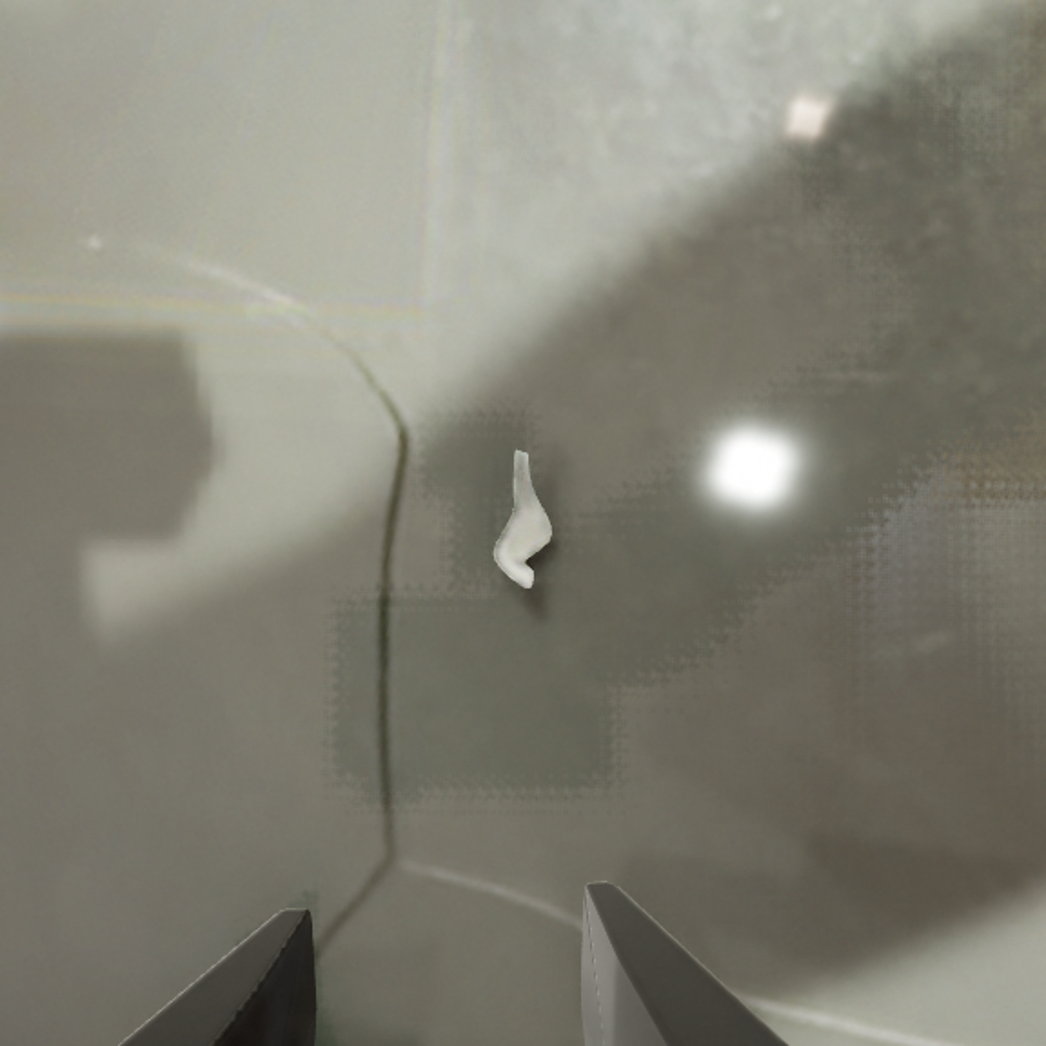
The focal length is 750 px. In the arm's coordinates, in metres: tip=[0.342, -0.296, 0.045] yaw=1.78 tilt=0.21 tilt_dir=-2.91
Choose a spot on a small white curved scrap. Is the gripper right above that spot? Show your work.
Small white curved scrap: at (518, 534)
Spot straight below the gripper: (462, 773)
Gap right in the image ≈ 0.009 m
Gap up in the image ≈ 0.041 m
Image right, in the arm's axes = (cos(yaw), sin(yaw)) = (cos(1.78), sin(1.78)) = (-0.208, 0.978)
Image up, in the arm's axes = (-sin(yaw), cos(yaw)) = (-0.978, -0.208)
Move = gap right × image right + gap up × image up = 0.009 × (-0.208, 0.978) + 0.041 × (-0.978, -0.208) = (-0.042, 0.000) m
Target = tip + move = (0.342, -0.296) + (-0.042, 0.000) = (0.300, -0.296) m
Length of the move = √((-0.042)² + 0.000²) = 0.042 m
Lined up (within 0.02 m)? 0.042 ≥ 0.02, so no
